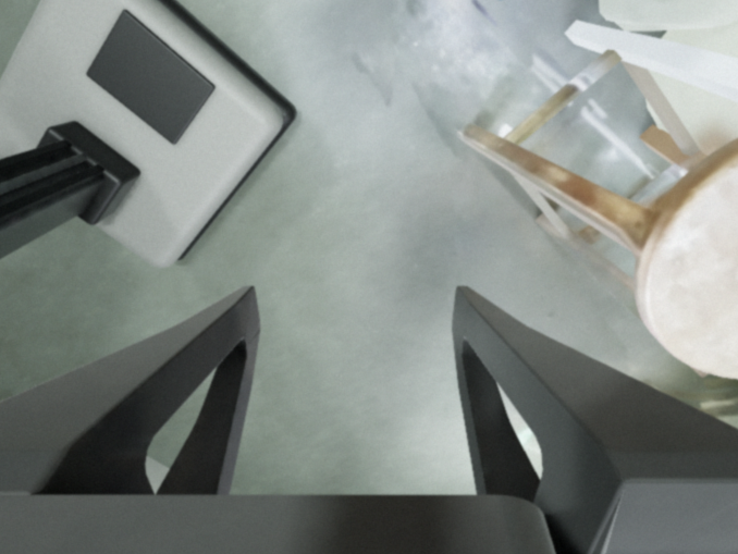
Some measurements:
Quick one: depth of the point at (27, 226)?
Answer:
around 750 mm
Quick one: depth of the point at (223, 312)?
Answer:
around 101 mm
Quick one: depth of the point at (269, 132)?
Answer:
around 958 mm
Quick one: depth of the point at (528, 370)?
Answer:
around 74 mm
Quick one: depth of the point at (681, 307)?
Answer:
around 495 mm
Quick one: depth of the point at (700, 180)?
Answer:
around 439 mm
